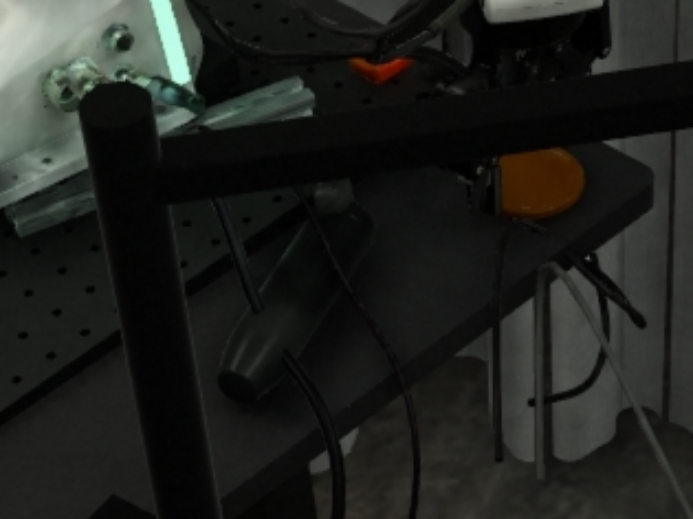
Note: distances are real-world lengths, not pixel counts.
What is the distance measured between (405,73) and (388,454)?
988 millimetres

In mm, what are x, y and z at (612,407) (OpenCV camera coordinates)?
(262, 146, 2408)

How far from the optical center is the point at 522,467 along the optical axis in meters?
2.46

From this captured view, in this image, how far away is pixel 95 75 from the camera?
1.40 m

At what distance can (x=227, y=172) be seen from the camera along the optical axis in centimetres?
105.5

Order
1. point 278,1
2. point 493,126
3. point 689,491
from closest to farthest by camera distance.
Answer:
point 493,126, point 278,1, point 689,491

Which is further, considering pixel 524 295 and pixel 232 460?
pixel 524 295

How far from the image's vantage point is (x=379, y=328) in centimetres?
140.2

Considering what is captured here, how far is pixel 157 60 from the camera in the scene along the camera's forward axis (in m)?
1.47

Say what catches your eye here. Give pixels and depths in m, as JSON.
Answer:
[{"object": "black cylinder", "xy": [289, 304], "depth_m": 1.367}]

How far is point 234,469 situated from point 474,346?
121.9cm

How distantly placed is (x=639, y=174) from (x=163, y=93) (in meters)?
0.30

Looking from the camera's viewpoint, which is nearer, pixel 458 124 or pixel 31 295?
pixel 458 124

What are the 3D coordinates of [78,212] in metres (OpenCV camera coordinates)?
(-0.161, -0.028, 1.471)

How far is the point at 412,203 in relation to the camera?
1485 millimetres

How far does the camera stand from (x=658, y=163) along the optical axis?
89.11 inches

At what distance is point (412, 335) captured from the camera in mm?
1396

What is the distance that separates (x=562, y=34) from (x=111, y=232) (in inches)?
15.60
